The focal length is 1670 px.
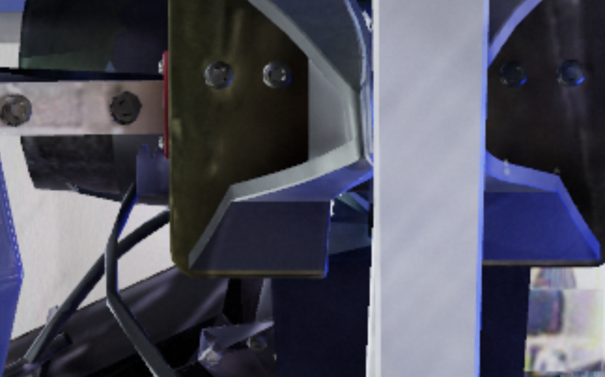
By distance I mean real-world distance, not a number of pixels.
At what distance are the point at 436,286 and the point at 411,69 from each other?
0.014 meters

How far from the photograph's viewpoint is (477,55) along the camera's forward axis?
0.087 m

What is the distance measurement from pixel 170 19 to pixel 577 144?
0.074 metres

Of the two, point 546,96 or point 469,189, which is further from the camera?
point 546,96

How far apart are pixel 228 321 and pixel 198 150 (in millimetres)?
166

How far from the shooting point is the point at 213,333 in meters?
0.437

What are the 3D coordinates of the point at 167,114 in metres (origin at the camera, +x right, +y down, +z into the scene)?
(-0.024, -0.013, 0.302)

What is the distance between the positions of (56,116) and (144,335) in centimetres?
5.5

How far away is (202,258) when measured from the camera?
0.958ft

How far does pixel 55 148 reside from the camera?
0.390 m

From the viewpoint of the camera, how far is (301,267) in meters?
0.293

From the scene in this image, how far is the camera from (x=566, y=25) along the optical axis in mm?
288

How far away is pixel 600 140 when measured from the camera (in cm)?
28.9

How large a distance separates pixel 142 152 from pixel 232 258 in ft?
0.102

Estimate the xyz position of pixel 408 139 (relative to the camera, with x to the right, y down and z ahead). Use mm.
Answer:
(6, -3, 90)

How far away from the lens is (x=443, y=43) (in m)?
0.087

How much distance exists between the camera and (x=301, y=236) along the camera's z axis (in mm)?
287

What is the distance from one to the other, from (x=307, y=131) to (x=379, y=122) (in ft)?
0.665

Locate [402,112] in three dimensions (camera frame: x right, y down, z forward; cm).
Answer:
(0.5, -0.4, 8.9)
